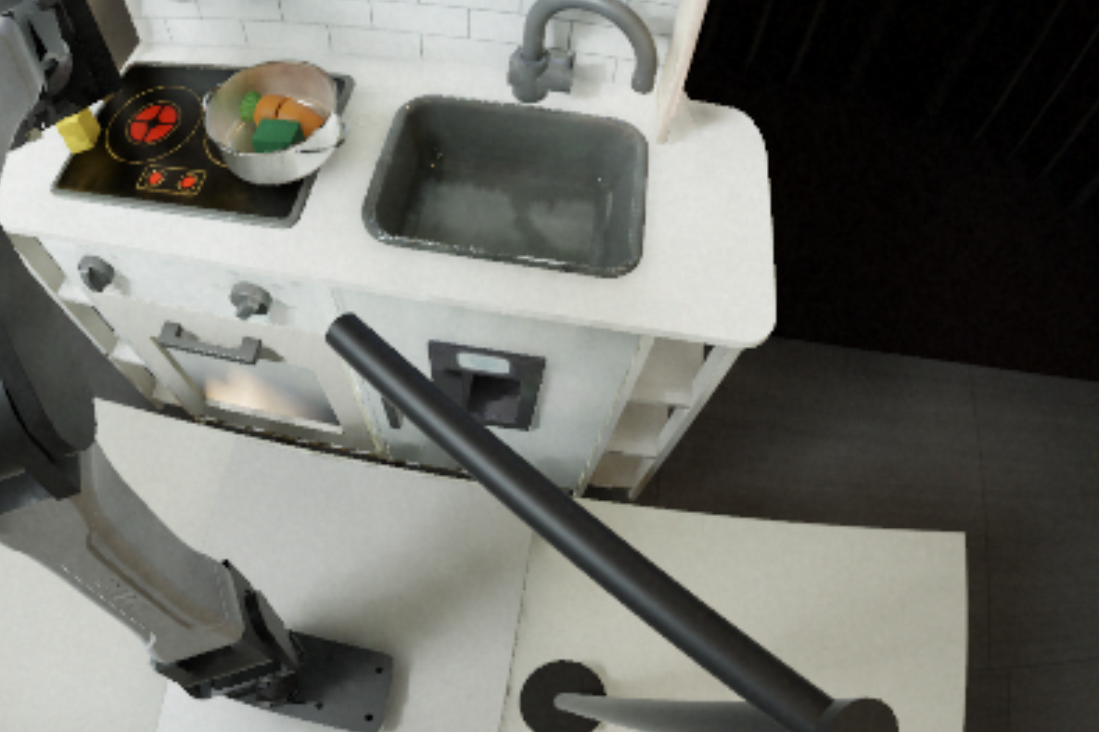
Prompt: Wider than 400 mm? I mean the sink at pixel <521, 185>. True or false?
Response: false

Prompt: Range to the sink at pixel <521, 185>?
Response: 710 mm

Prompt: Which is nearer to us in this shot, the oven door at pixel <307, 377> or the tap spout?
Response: the tap spout

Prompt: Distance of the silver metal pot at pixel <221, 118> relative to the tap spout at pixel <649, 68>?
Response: 389 mm

